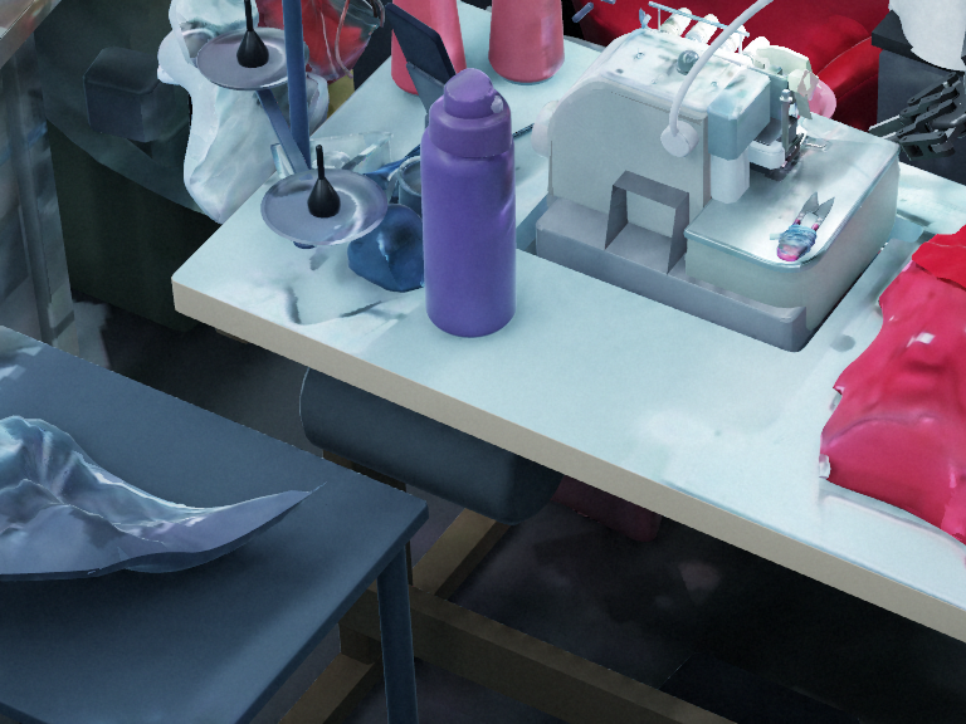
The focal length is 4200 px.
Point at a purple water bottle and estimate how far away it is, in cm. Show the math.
Location: (477, 288)
Opposite edges: (422, 232), (515, 231)
Apparent size = √((515 - 422)² + (232 - 231)²) = 93 px
Actual size ≈ 9.1 cm
Depth = focal length · actual size / apparent size = 4200 · 9.1 / 93 = 411.0 cm
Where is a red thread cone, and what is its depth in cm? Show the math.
Location: (516, 24)
Opposite edges: (489, 42), (563, 42)
Apparent size = 563 - 489 = 74 px
Actual size ≈ 7.8 cm
Depth = focal length · actual size / apparent size = 4200 · 7.8 / 74 = 442.7 cm
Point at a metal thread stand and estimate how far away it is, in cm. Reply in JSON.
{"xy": [313, 221], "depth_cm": 412.4}
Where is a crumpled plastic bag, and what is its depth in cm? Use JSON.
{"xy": [94, 537], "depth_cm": 396.1}
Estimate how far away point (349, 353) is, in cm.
418.4
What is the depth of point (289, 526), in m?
4.189
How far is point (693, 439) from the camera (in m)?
4.087
